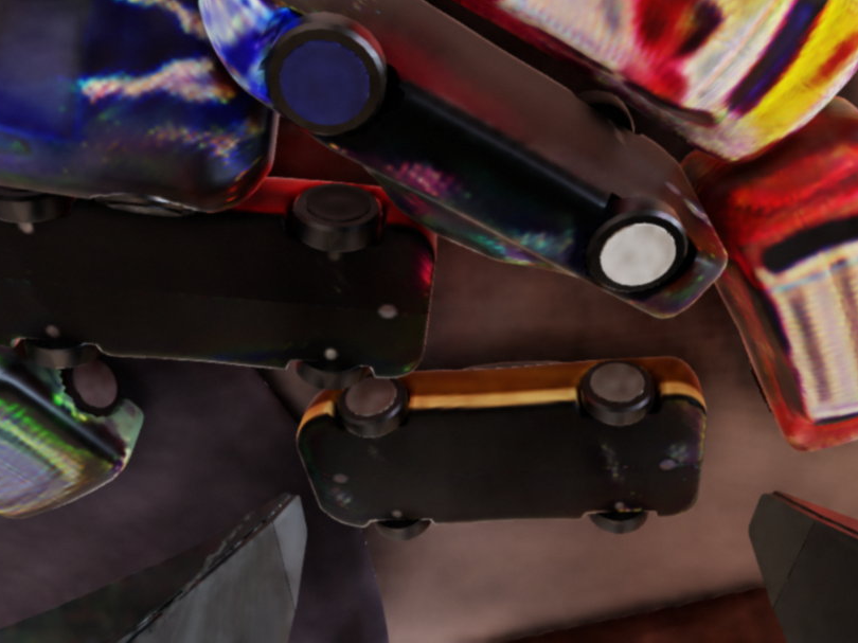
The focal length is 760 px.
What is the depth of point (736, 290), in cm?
11.2
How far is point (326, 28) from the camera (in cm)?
7.1
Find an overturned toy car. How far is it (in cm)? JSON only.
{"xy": [523, 448], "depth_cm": 12.9}
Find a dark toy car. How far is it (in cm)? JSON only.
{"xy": [552, 159], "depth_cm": 8.4}
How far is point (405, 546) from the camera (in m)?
0.177
